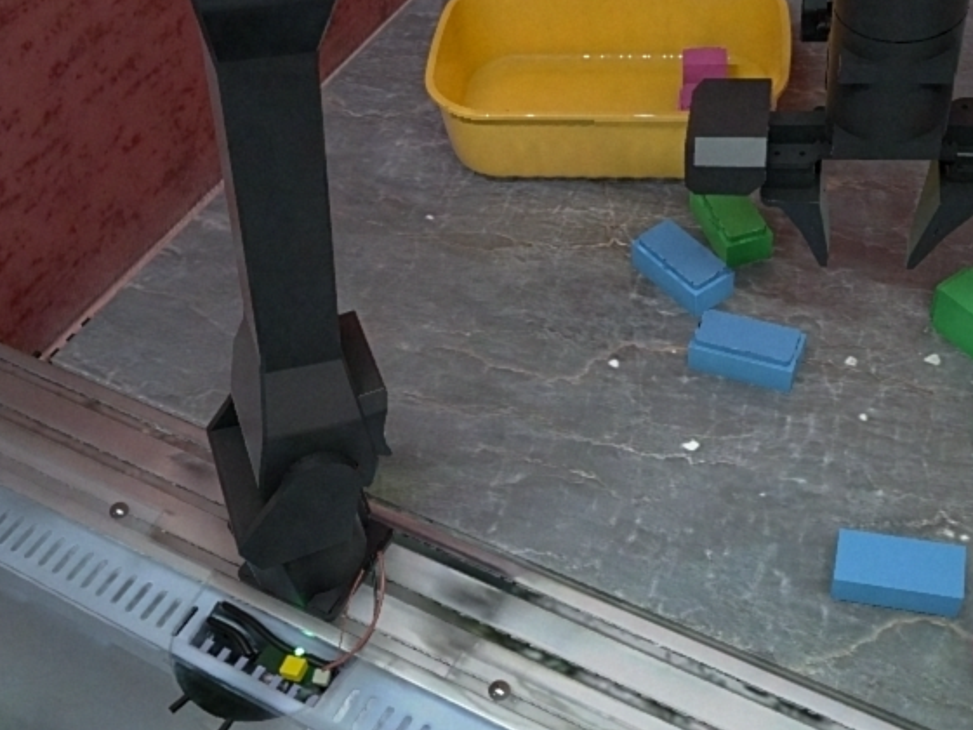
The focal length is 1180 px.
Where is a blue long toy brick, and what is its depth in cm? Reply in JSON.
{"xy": [709, 348], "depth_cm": 70.0}
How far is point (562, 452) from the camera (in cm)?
68.7
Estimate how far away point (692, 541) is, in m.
0.646
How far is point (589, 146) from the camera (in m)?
0.787
